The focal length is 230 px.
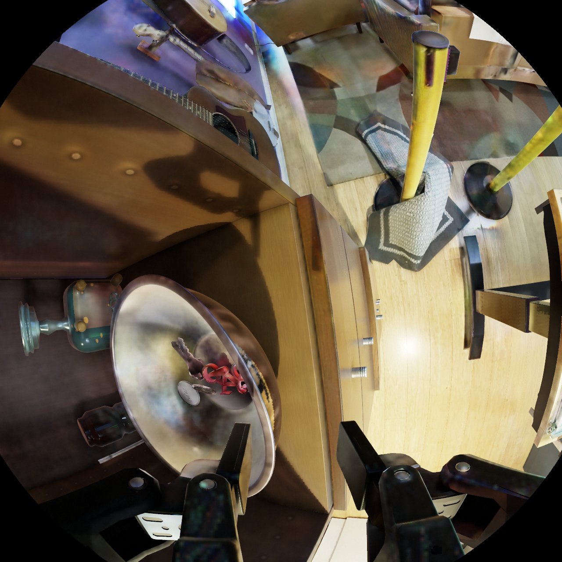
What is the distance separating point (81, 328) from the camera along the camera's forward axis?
180 millimetres

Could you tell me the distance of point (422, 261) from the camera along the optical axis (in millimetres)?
990

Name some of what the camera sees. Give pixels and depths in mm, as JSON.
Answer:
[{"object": "grey rug", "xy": [405, 226], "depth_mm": 968}, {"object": "instrument wall hanger", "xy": [157, 56], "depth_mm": 416}, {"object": "teal pedestal ornament", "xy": [80, 319], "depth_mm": 189}, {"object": "stringed instrument", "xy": [204, 37], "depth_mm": 483}, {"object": "barrier post", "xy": [420, 140], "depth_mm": 436}]

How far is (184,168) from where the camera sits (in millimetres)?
103

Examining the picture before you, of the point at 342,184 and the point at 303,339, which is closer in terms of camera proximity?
the point at 303,339

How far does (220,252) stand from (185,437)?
20.3 centimetres

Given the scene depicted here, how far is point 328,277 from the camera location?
17.9 cm

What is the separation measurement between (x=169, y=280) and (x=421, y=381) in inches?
54.25

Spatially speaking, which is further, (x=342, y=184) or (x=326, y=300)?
(x=342, y=184)

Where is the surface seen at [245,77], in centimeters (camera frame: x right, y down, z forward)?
(-24.0, -138.3, 109.1)

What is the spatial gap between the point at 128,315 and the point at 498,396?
171.8cm

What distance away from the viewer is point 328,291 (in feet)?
0.575

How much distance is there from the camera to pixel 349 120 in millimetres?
1163

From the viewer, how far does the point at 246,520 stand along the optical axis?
0.517 feet

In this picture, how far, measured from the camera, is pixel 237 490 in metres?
0.046

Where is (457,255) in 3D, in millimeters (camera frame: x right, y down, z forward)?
(940, -135, 954)

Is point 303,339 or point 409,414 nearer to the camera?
point 303,339

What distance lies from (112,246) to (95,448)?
0.362 metres
